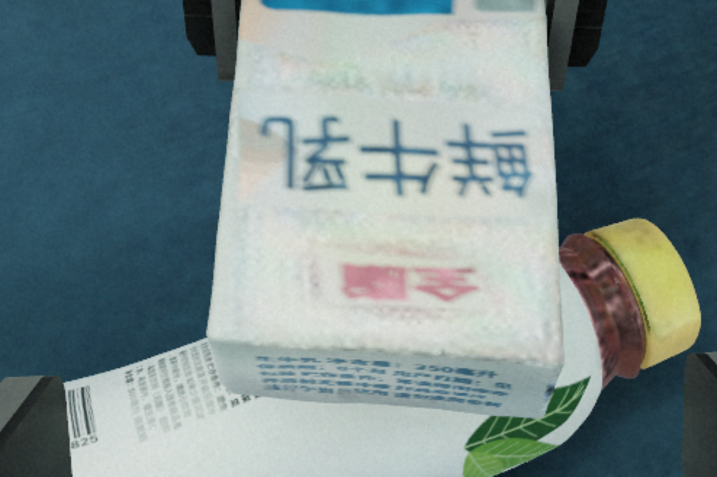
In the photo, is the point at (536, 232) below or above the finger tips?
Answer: above
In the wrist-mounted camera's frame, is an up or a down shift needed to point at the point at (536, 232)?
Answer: up
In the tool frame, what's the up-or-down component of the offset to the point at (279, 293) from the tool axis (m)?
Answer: 0.006 m up
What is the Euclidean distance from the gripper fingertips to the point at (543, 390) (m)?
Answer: 0.054 m
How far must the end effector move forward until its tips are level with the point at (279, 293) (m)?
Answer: 0.038 m
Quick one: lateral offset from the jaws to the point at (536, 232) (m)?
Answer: 0.031 m right
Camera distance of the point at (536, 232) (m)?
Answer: 0.195 m
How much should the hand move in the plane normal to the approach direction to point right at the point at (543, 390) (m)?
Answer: 0.032 m right, 0.014 m down
